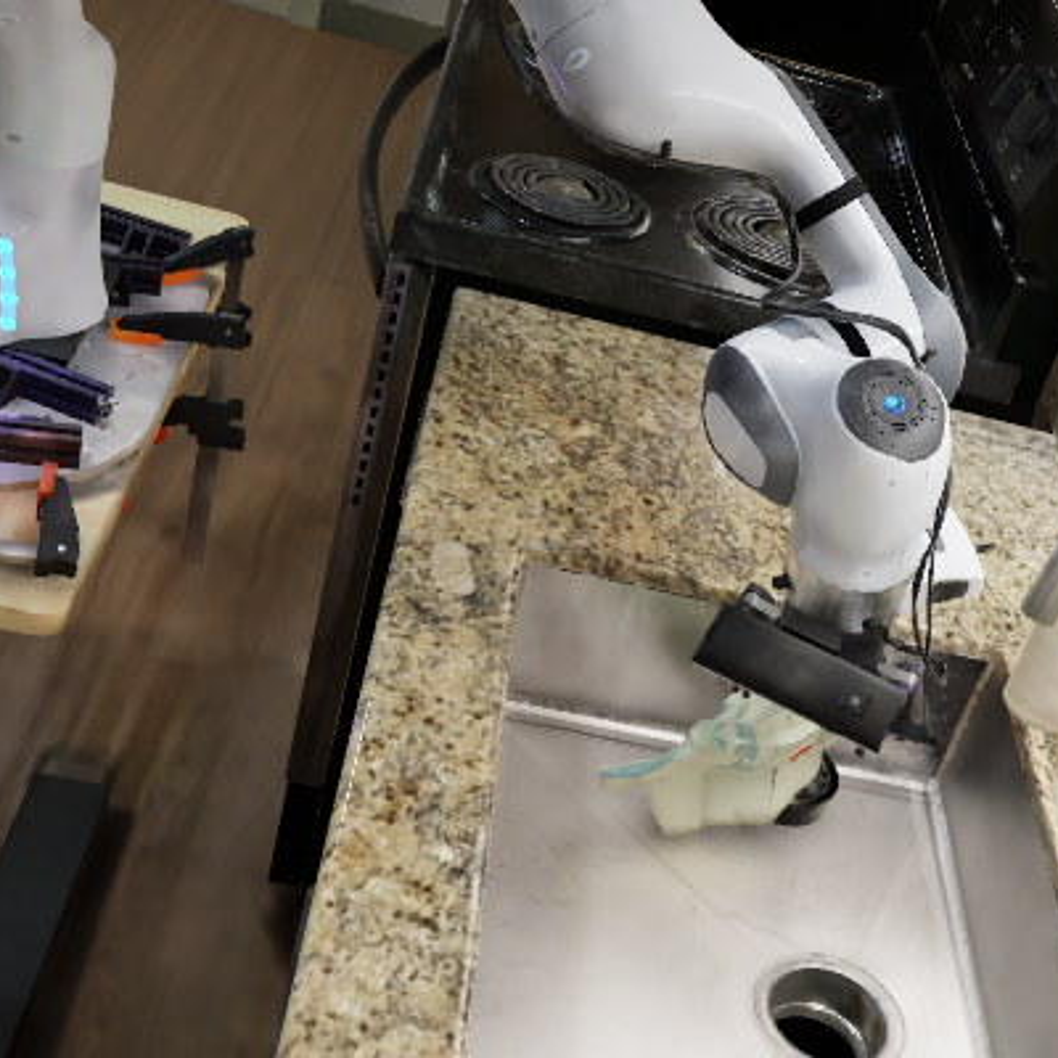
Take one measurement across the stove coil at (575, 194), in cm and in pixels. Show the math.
True size ≈ 15.2 cm
Endpoints: (492, 167), (639, 216)
Size in pixels = sqrt((639 - 492)^2 + (216 - 167)^2) = 155 px
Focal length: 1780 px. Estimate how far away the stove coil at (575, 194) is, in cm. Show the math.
Distance from the camera = focal length * true size / size in pixels = 1780 * 15.2 / 155 = 174.6 cm
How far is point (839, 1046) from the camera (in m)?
1.357
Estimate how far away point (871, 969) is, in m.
1.317
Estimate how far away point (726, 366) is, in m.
1.107
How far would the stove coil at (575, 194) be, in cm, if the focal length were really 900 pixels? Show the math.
Distance from the camera = focal length * true size / size in pixels = 900 * 15.2 / 155 = 88.3 cm
